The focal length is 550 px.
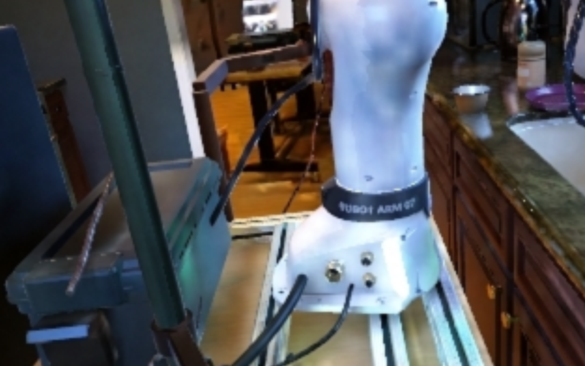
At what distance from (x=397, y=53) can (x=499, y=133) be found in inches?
26.87

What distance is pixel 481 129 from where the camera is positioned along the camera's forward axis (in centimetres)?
113.6

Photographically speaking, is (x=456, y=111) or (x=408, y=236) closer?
(x=408, y=236)

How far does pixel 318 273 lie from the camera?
67.5 cm

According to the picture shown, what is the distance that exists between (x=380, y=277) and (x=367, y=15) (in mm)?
315

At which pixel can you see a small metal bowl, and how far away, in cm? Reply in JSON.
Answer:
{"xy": [470, 105], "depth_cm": 122.8}

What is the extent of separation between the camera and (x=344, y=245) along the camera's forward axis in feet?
2.139

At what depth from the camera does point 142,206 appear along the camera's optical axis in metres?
0.454

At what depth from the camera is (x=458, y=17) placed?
209.9cm

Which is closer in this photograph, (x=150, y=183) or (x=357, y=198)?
(x=150, y=183)

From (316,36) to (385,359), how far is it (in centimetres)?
35.3

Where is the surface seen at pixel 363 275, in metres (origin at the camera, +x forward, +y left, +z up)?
(0.659, -0.086, -0.112)

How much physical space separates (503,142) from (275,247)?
0.504 metres

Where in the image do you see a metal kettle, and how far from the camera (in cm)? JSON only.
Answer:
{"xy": [509, 27], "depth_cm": 166.4}

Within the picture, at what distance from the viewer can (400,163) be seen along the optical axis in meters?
0.616

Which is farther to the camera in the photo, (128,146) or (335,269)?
(335,269)

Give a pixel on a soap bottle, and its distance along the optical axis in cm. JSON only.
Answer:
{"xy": [531, 66], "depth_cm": 131.3}

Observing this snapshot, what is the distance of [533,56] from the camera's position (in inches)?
51.32

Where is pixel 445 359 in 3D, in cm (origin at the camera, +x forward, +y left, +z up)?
(58.0, -16.5, -19.0)

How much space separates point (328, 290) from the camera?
0.682 metres
